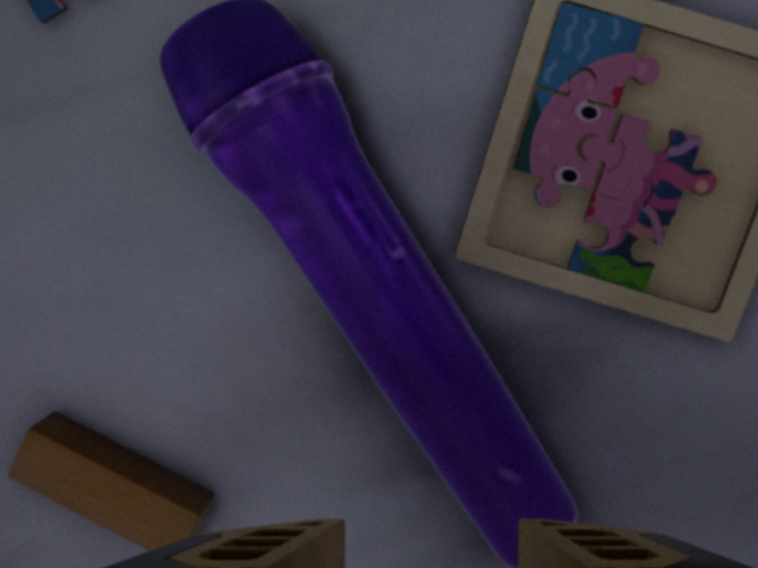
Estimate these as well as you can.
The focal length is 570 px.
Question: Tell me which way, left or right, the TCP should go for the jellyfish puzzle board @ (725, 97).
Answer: right

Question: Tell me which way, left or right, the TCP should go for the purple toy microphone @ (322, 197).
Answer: left

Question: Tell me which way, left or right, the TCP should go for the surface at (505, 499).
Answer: right

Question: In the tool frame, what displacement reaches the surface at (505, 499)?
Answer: right: 2.5 cm; down: 1.3 cm; forward: 4.9 cm

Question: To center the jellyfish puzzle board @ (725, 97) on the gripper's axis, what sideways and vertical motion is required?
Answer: right: 10.4 cm; up: 12.5 cm

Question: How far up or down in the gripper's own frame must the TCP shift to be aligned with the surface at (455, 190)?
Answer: up: 9.2 cm

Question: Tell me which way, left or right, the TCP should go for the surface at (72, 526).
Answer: left

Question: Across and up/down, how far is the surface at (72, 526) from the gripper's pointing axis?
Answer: left: 15.4 cm; down: 5.0 cm

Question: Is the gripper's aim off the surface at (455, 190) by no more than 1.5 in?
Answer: no

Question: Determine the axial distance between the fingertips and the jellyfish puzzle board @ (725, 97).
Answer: around 6.1 cm

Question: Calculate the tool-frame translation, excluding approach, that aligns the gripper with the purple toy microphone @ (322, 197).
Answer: left: 3.4 cm; up: 8.8 cm

